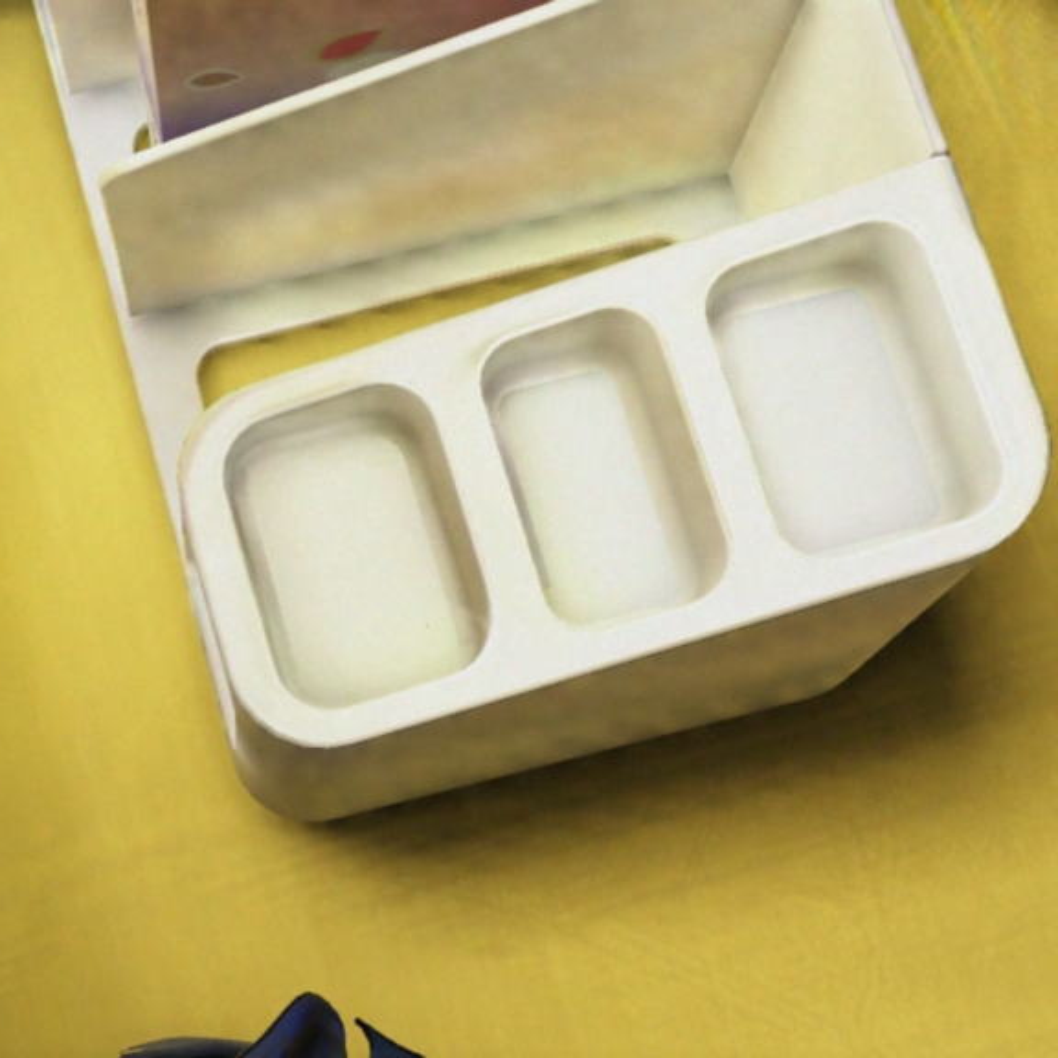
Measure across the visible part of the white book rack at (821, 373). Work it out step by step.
True size ≈ 22.5 cm
Edges: (491, 23), (676, 730)
Size in pixels = √((676 − 491)² + (730 − 23)²) = 731 px
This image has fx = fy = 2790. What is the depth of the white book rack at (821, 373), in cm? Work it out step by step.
Distance = focal length × true size ÷ size in pixels = 2790 × 22.5 ÷ 731 = 85.9 cm
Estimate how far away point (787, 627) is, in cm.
77.3
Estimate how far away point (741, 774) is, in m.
0.915
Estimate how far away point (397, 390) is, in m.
0.795
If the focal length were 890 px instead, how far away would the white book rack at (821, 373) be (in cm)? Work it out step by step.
Distance = focal length × true size ÷ size in pixels = 890 × 22.5 ÷ 731 = 27.4 cm
